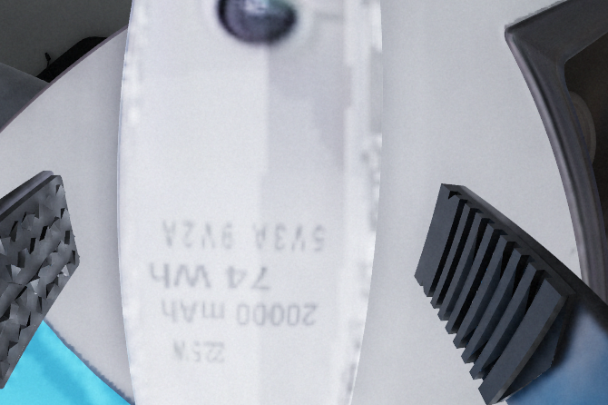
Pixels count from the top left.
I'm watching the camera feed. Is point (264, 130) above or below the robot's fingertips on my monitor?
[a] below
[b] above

[b] above

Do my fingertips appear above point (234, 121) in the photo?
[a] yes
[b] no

[b] no

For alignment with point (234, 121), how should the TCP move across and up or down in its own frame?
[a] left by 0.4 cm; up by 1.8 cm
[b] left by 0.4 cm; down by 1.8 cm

[a] left by 0.4 cm; up by 1.8 cm

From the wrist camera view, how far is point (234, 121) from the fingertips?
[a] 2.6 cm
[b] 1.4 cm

[a] 2.6 cm

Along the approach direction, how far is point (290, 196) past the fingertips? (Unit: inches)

0.5 in

